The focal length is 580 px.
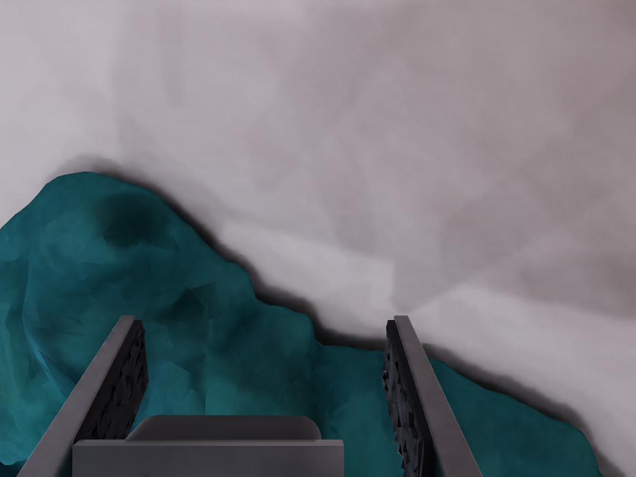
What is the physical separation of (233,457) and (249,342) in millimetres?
145

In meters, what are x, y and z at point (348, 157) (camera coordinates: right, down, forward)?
(0.009, -0.025, 0.179)

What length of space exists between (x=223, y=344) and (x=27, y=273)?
0.240 ft

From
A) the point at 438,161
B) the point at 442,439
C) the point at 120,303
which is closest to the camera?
the point at 442,439

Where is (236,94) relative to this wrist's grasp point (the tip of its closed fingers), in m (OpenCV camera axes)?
(-0.010, -0.079, 0.010)

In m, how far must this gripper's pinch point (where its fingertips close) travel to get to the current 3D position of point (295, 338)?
0.034

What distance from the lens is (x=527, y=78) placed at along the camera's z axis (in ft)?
0.502

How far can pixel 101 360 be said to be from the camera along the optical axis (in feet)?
0.480

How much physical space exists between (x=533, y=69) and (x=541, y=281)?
64 millimetres

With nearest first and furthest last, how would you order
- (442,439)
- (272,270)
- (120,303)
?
(442,439) → (120,303) → (272,270)

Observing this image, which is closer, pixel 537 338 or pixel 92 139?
pixel 537 338

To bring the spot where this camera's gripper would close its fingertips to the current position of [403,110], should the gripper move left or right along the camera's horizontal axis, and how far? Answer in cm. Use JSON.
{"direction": "right", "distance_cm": 4.0}

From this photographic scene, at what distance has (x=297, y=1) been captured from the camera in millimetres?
161

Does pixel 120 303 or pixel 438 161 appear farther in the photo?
pixel 120 303

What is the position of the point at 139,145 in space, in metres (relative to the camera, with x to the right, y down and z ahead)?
(-0.065, -0.034, 0.209)

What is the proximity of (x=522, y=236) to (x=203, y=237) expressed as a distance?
0.114 metres

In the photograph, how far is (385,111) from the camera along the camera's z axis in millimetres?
168

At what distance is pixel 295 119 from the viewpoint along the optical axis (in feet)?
0.588

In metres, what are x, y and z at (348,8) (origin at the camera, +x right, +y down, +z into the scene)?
(0.008, -0.062, 0.157)

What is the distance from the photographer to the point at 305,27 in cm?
16.4

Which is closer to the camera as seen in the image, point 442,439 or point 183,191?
point 442,439

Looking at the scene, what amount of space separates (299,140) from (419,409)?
0.090m

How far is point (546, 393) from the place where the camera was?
200 mm

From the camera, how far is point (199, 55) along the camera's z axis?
0.182m

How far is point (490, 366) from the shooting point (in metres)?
0.202

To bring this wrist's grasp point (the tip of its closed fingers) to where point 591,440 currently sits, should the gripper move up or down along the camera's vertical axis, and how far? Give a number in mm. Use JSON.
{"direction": "down", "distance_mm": 36}

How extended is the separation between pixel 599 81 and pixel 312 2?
0.253ft
